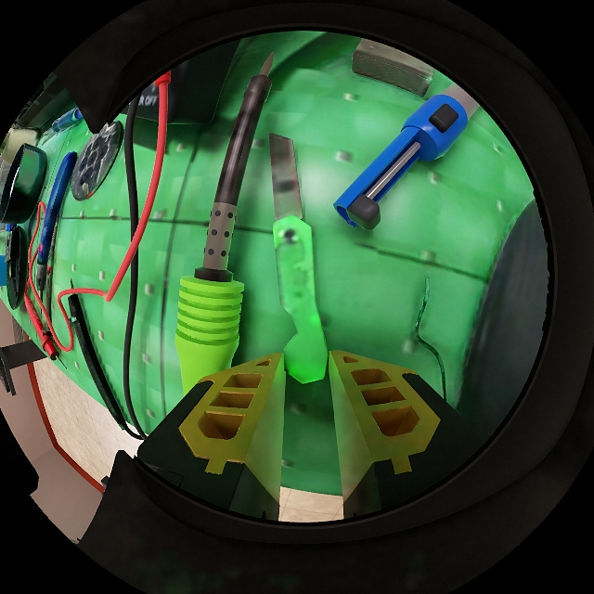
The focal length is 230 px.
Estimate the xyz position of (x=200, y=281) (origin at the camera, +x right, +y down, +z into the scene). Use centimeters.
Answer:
(-3.4, -0.5, 7.6)

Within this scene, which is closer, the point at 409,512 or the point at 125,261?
the point at 409,512

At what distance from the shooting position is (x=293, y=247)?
3.59 inches

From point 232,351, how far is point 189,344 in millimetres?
17

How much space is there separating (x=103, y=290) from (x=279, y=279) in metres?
0.117

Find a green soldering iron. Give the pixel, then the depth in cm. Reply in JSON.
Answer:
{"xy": [210, 315], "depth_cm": 7.6}

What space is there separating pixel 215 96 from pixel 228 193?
0.067 meters

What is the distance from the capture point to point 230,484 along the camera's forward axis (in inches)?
1.17

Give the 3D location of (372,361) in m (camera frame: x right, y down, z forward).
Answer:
(0.027, 0.023, 0.078)

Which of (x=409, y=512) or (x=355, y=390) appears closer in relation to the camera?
(x=409, y=512)

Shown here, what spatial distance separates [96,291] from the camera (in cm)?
10.9

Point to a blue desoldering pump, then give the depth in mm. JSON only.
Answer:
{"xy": [416, 138], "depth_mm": 74}

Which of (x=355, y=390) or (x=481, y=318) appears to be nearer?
(x=355, y=390)

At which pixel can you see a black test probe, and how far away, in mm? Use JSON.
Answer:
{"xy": [80, 331], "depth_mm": 108}

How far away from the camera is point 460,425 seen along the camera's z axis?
0.121 feet

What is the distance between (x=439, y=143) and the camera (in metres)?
0.067

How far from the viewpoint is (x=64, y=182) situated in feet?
0.345

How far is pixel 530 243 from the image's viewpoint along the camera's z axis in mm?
61

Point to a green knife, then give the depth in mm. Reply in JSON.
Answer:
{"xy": [300, 281], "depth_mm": 92}

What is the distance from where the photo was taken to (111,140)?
10.1 cm

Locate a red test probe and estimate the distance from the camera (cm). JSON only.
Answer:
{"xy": [47, 341], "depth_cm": 11.9}
